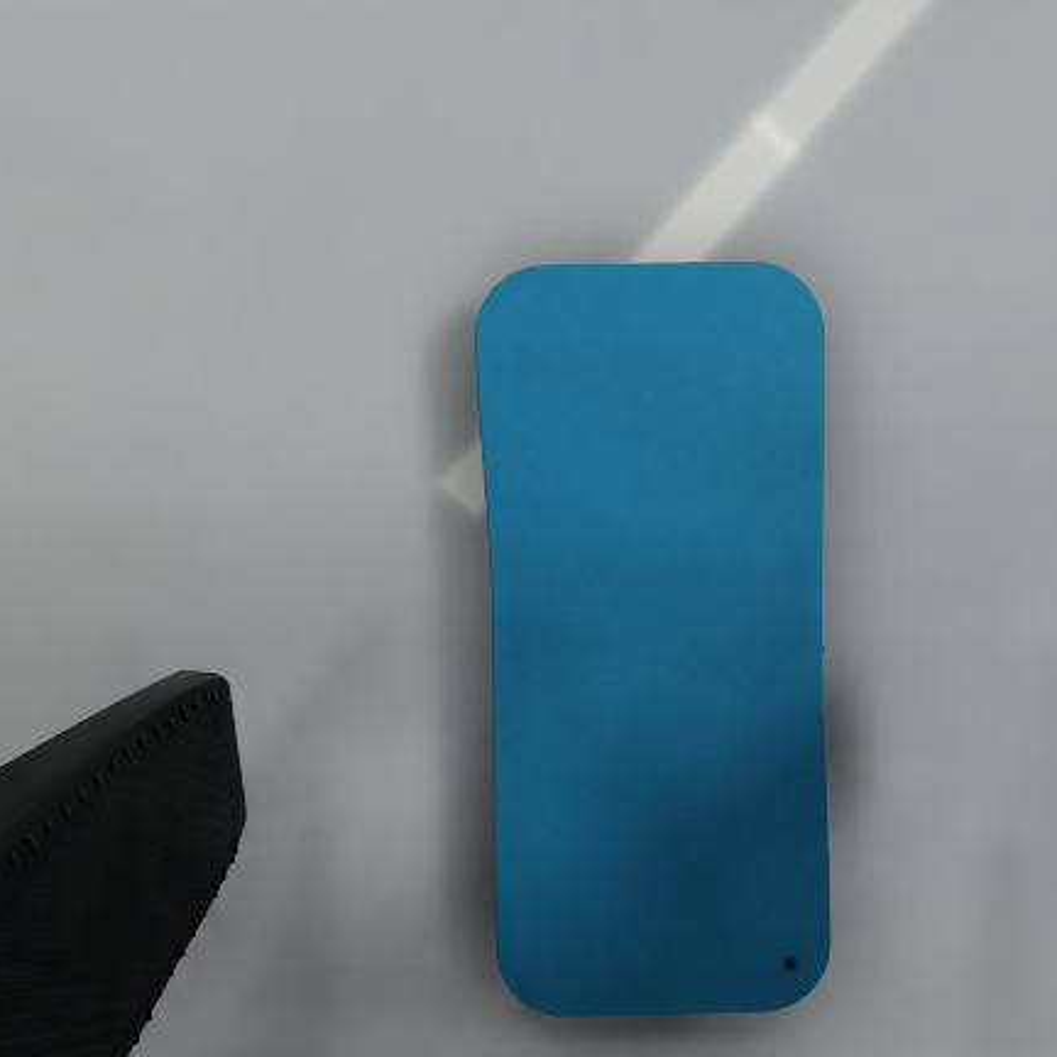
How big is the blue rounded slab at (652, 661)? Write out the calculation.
True size ≈ 10.8 cm
Edge pixels: (648, 262), (657, 1015)
Size in the image = √((657 - 648)² + (1015 - 262)²) = 753 px
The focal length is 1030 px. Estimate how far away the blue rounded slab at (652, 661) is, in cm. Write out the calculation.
Distance = focal length · true size / size in the image = 1030 · 10.8 / 753 = 14.8 cm
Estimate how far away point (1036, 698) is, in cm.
16.5
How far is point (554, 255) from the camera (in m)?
0.158
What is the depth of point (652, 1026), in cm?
16.9
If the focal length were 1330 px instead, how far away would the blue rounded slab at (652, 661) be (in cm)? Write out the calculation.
Distance = focal length · true size / size in the image = 1330 · 10.8 / 753 = 19.1 cm
